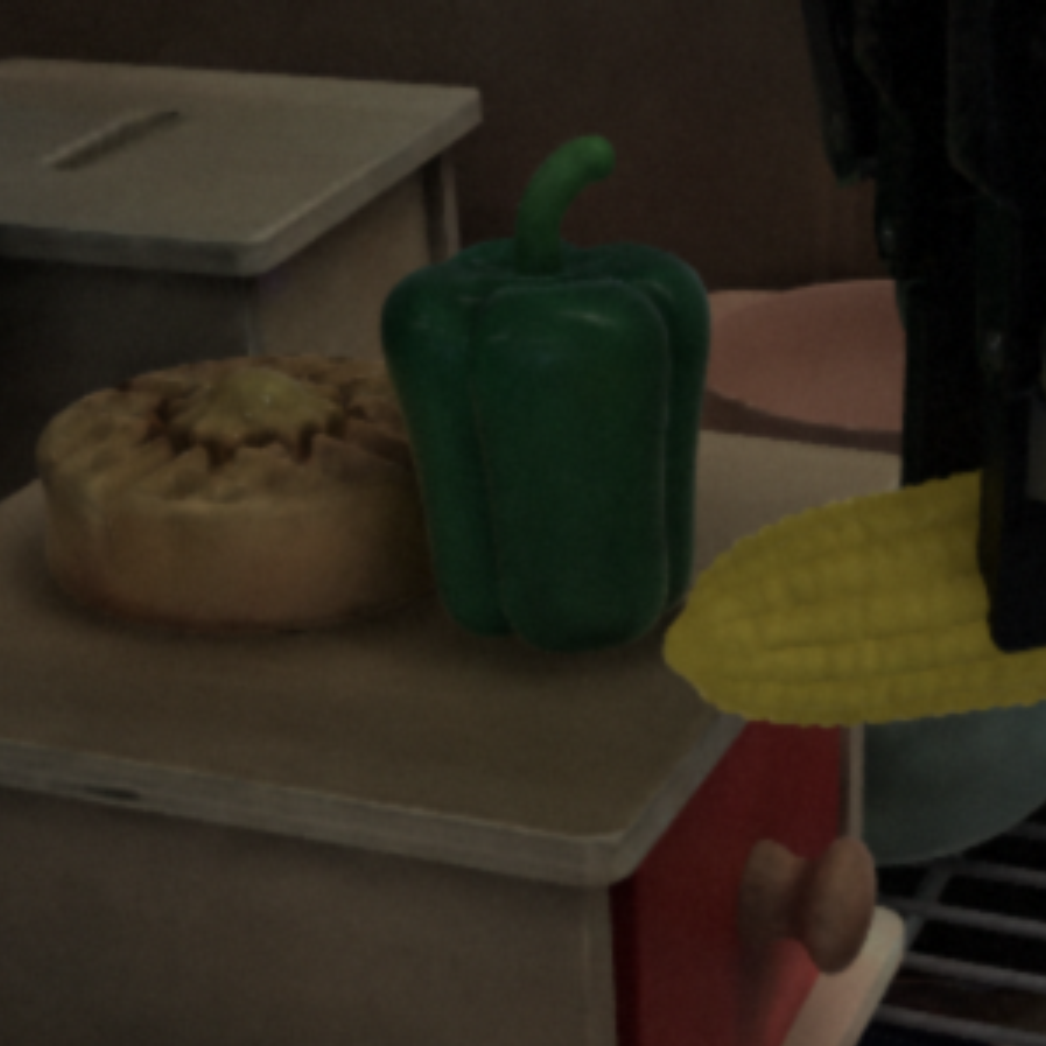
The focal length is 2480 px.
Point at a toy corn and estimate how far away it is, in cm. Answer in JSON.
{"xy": [879, 568], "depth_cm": 31.5}
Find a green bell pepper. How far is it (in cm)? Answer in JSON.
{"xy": [536, 334], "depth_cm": 35.5}
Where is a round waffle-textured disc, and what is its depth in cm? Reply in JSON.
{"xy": [141, 495], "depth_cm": 38.4}
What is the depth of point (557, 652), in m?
0.384
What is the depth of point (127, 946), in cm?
38.5
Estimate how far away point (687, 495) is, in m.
0.388
